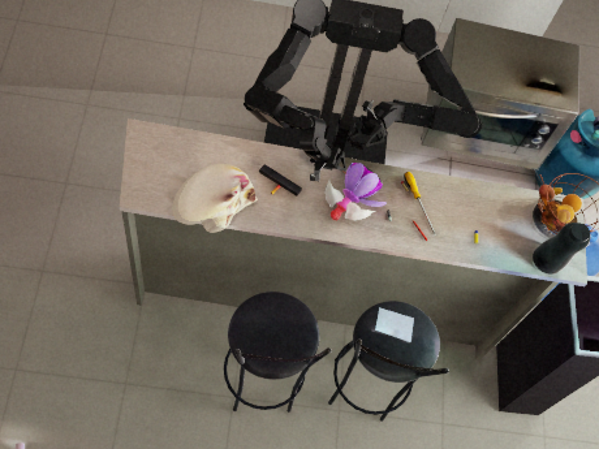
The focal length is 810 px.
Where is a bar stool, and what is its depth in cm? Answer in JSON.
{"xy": [292, 346], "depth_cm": 298.0}
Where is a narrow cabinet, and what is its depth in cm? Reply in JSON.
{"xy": [529, 381], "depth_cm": 341.2}
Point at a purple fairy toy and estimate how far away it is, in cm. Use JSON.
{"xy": [361, 176], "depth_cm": 285.1}
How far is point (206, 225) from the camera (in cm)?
282.0
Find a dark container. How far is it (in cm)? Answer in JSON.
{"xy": [555, 247], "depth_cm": 279.5}
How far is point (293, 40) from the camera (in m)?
2.842
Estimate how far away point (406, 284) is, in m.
3.355
